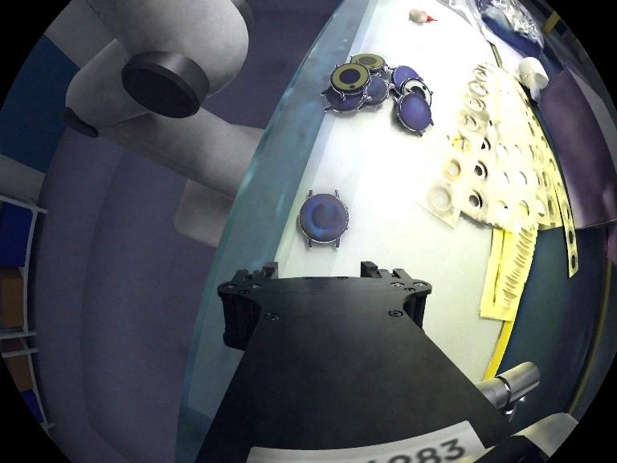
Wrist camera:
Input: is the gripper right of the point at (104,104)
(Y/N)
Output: Y
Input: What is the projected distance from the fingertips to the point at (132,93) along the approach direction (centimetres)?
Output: 2.4
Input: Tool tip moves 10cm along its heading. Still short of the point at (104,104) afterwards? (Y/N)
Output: N
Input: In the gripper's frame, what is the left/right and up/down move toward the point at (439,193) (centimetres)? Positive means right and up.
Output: [13.7, 6.8]
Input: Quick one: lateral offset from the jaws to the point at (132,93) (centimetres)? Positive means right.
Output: -20.4
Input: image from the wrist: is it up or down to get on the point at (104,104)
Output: up
